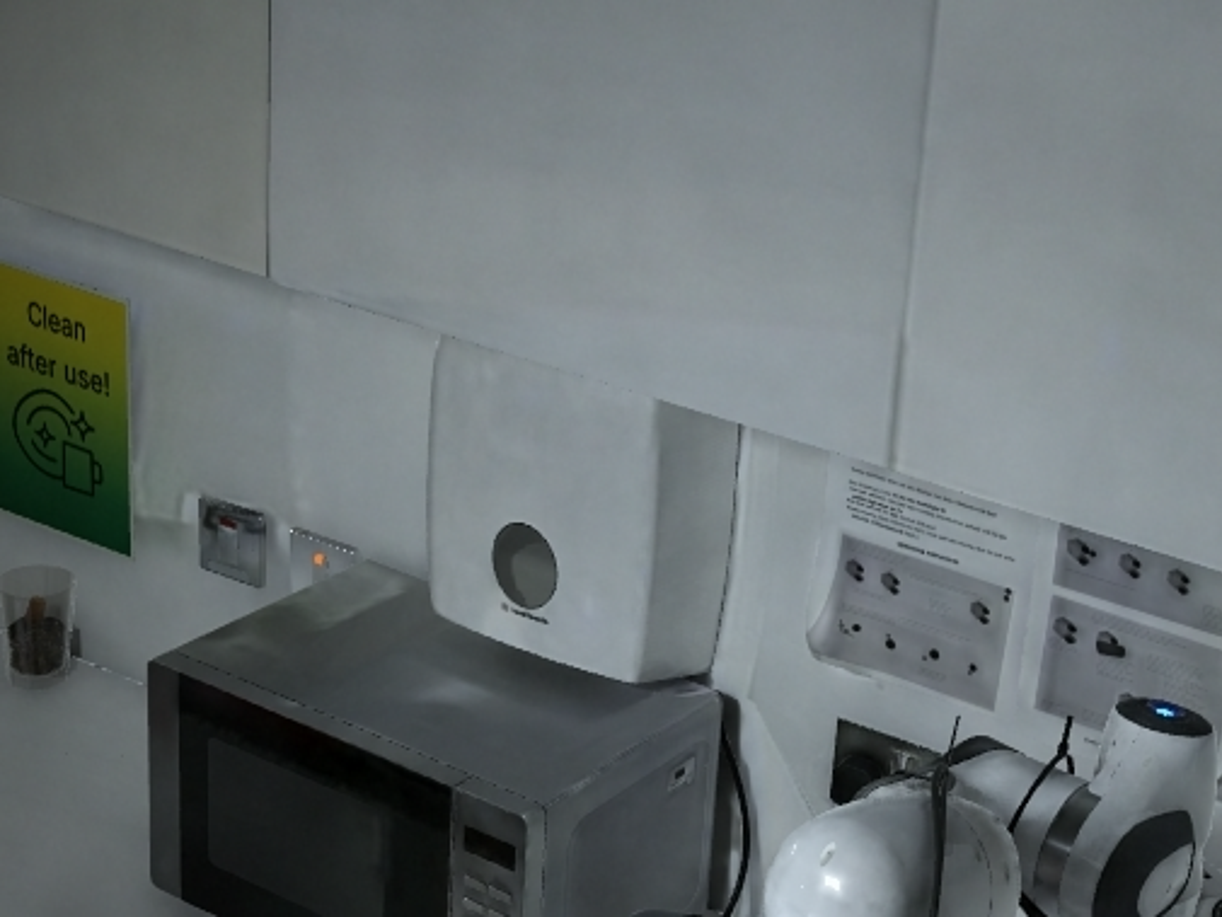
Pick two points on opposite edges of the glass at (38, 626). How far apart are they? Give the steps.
Real span: about 13.5 cm
Endpoints: (38, 563), (38, 688)
Span in the image = 688 - 563 = 125 px
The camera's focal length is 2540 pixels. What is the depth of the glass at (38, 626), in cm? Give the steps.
Distance from the camera = focal length * real span / span in the image = 2540 * 13.5 / 125 = 274.3 cm
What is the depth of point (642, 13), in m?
1.86
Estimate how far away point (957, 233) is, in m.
1.78
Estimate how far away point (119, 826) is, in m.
2.49
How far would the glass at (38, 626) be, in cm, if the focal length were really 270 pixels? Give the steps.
Distance from the camera = focal length * real span / span in the image = 270 * 13.5 / 125 = 29.2 cm
